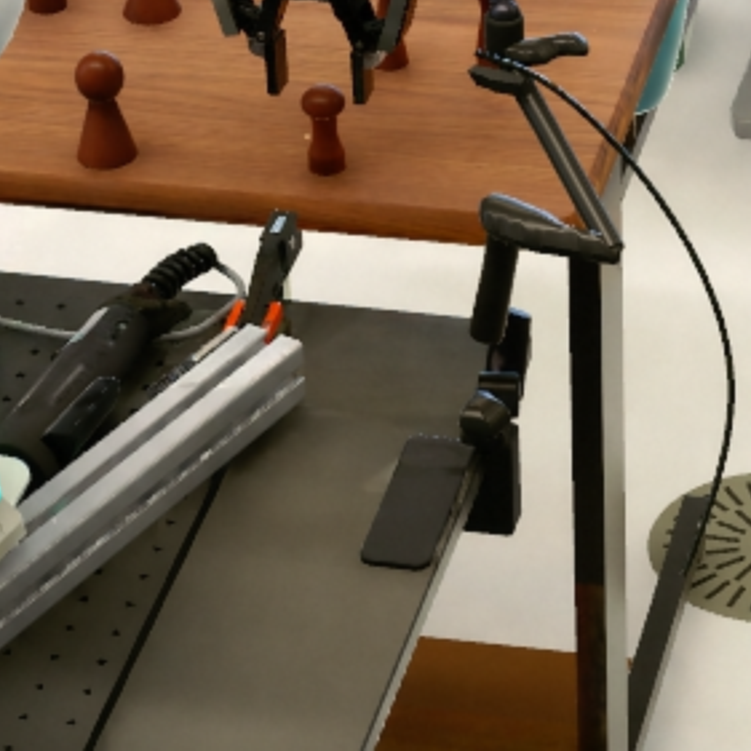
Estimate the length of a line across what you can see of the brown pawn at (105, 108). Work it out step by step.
Real size ≈ 7.7 cm
Edges: (104, 51), (108, 170)
Size in the image = √((108 − 104)² + (170 − 51)²) = 119 px
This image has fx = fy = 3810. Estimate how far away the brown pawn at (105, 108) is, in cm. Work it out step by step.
Distance = focal length × real size ÷ size in the image = 3810 × 7.7 ÷ 119 = 246.5 cm
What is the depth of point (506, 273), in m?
2.091
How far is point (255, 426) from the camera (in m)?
2.145
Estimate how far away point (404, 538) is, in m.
2.080
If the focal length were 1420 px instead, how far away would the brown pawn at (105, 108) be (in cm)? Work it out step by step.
Distance = focal length × real size ÷ size in the image = 1420 × 7.7 ÷ 119 = 91.9 cm
